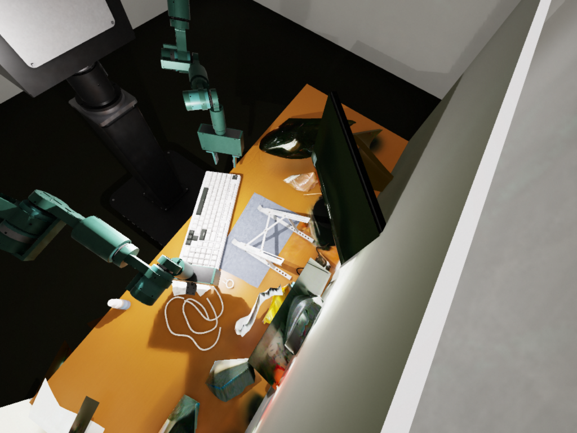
What distance separates the black pouch @ column 301, row 309 from the camera (cm)? Leave out the unit.
72.4
If I'm looking through this camera, how far away is the silver folding laptop stand @ column 262, row 257 (cm)? Leave out the unit.
84.6
Could you estimate how far the black monitor @ column 353, row 220 is from the camera (cm)? Leave out the unit.
75.2
camera to the long black box @ column 314, row 280 distance pls
In cm, please. Leave out the unit.
79.8
Give me the depth of the spot at pixel column 3, row 308. In cm, please. Leave out the unit.
143.9
